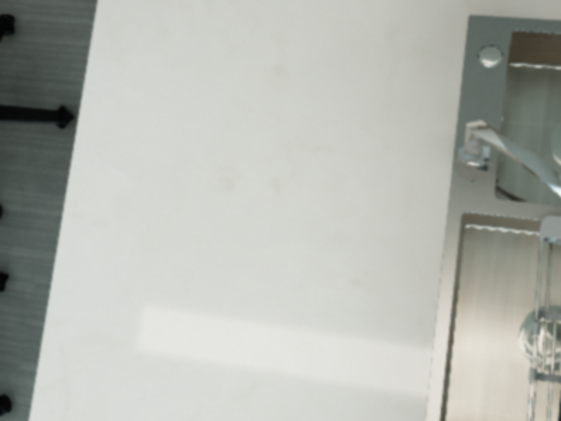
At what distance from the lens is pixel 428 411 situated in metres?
1.539

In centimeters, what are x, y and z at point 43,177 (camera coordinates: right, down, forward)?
(-67.1, -9.4, 257.9)

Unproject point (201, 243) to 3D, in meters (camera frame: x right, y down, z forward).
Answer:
(-0.141, 0.059, 1.646)

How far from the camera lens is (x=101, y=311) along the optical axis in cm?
167.0

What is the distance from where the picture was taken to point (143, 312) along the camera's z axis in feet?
5.427

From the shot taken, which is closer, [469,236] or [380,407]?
[380,407]

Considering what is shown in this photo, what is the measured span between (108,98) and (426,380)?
76.3 cm

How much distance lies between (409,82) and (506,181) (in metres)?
0.306

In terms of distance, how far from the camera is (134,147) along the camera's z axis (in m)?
1.689

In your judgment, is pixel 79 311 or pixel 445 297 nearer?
pixel 445 297

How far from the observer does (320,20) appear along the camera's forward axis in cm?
164.4

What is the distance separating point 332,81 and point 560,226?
1.494ft

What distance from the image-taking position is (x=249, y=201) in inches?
64.42

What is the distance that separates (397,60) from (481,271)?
0.438 meters

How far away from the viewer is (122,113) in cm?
170.1

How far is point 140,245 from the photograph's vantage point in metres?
1.668
